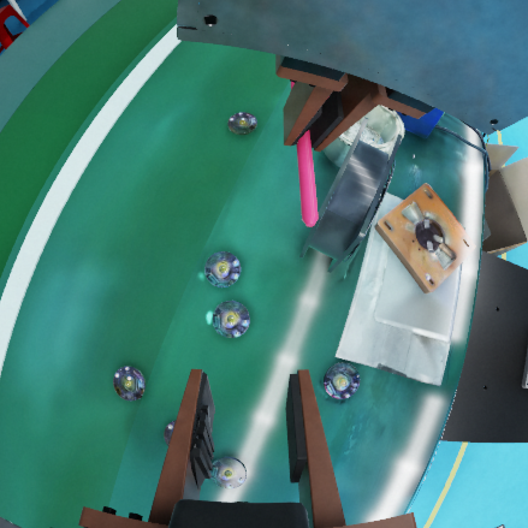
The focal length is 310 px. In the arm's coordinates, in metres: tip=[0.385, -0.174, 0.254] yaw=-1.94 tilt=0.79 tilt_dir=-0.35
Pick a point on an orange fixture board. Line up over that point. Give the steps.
Orange fixture board: pixel (421, 214)
Going straight down, the gripper lands at: (258, 360)
Gap right in the image ~ 0.202 m
Gap up in the image ~ 0.165 m
Image right, in the arm's axes = (cos(yaw), sin(yaw)) = (cos(-1.94), sin(-1.94)) = (-0.361, -0.933)
Image up, in the arm's axes = (-sin(yaw), cos(yaw)) = (0.933, -0.361)
Move = gap right * image right + gap up * image up = 0.202 * (-0.361, -0.933) + 0.165 * (0.933, -0.361) = (0.081, -0.248) m
Goal = tip + move = (0.385, -0.174) + (0.081, -0.248) = (0.466, -0.422) m
Length of the move = sqrt(0.081**2 + (-0.248)**2) = 0.261 m
Lined up before moving (within 0.02 m)? 0.261 >= 0.02, so no
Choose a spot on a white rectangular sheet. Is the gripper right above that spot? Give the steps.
White rectangular sheet: pixel (405, 336)
Going straight down, the gripper lands at: (258, 360)
Gap right in the image ~ 0.168 m
Gap up in the image ~ 0.020 m
Image right, in the arm's axes = (cos(yaw), sin(yaw)) = (cos(-1.94), sin(-1.94)) = (-0.361, -0.933)
Image up, in the arm's axes = (-sin(yaw), cos(yaw)) = (0.933, -0.361)
Move = gap right * image right + gap up * image up = 0.168 * (-0.361, -0.933) + 0.020 * (0.933, -0.361) = (-0.042, -0.164) m
Goal = tip + move = (0.385, -0.174) + (-0.042, -0.164) = (0.343, -0.338) m
Length of the move = sqrt((-0.042)**2 + (-0.164)**2) = 0.169 m
Lined up (within 0.02 m)? 0.169 >= 0.02, so no
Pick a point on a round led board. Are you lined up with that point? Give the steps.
Round led board: pixel (223, 265)
Going straight down, the gripper lands at: (258, 360)
Gap right in the image ~ -0.039 m
Gap up in the image ~ 0.103 m
Image right, in the arm's axes = (cos(yaw), sin(yaw)) = (cos(-1.94), sin(-1.94)) = (-0.361, -0.933)
Image up, in the arm's axes = (-sin(yaw), cos(yaw)) = (0.933, -0.361)
Move = gap right * image right + gap up * image up = -0.039 * (-0.361, -0.933) + 0.103 * (0.933, -0.361) = (0.110, -0.001) m
Goal = tip + move = (0.385, -0.174) + (0.110, -0.001) = (0.495, -0.175) m
Length of the move = sqrt(0.110**2 + (-0.001)**2) = 0.110 m
Lined up (within 0.02 m)? 0.110 >= 0.02, so no
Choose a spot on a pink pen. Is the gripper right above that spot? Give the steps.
Pink pen: pixel (307, 167)
Going straight down, the gripper lands at: (258, 360)
Gap right in the image ~ 0.029 m
Gap up in the image ~ 0.109 m
Image right, in the arm's axes = (cos(yaw), sin(yaw)) = (cos(-1.94), sin(-1.94)) = (-0.361, -0.933)
Image up, in the arm's axes = (-sin(yaw), cos(yaw)) = (0.933, -0.361)
Move = gap right * image right + gap up * image up = 0.029 * (-0.361, -0.933) + 0.109 * (0.933, -0.361) = (0.091, -0.066) m
Goal = tip + move = (0.385, -0.174) + (0.091, -0.066) = (0.476, -0.240) m
Length of the move = sqrt(0.091**2 + (-0.066)**2) = 0.112 m
Lined up (within 0.02 m)? 0.112 >= 0.02, so no
